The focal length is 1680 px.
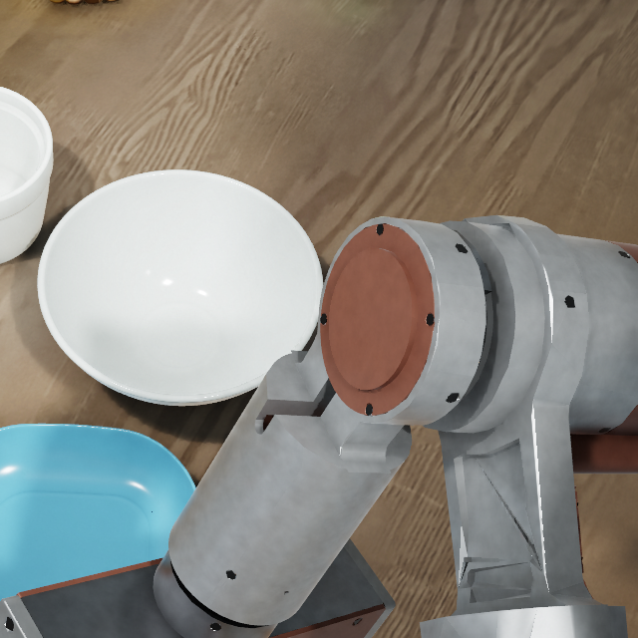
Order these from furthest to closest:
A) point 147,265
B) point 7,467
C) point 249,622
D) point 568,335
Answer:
point 147,265 > point 7,467 > point 249,622 > point 568,335

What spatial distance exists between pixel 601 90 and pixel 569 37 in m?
0.046

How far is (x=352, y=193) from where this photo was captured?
3.200 feet

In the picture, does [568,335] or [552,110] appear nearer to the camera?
[568,335]

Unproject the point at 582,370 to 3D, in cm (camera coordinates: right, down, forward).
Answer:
(8.0, 1.6, 50.8)

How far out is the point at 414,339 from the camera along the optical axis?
489 mm

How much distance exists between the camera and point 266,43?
3.401 ft

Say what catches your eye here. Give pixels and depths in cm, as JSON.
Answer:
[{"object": "large white bowl", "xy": [191, 276], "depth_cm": 91.2}]

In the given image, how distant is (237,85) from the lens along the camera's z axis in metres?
1.014

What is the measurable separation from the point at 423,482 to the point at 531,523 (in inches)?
14.64

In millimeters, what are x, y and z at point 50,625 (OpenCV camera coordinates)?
(-88, 100, 548)

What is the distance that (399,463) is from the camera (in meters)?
0.528

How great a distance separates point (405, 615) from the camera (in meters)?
0.827

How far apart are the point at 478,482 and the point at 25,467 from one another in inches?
14.77

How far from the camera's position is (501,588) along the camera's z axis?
0.512m

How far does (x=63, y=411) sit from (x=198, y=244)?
4.60 inches

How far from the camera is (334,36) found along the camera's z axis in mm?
1046

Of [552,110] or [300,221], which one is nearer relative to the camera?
[300,221]
